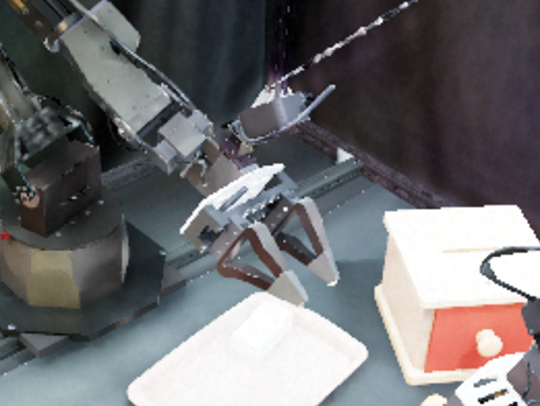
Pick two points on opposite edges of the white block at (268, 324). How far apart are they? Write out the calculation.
True span ≈ 7.3 cm
Edge pixels: (237, 356), (285, 308)
Apparent span = √((285 − 237)² + (356 − 308)²) = 68 px
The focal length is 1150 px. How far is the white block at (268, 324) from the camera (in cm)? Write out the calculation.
Depth = focal length × true span / apparent span = 1150 × 7.3 / 68 = 123.5 cm
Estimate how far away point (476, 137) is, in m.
1.327
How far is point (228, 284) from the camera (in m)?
1.259
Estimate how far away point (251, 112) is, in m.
0.964
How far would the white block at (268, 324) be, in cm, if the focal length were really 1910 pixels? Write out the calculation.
Depth = focal length × true span / apparent span = 1910 × 7.3 / 68 = 205.0 cm
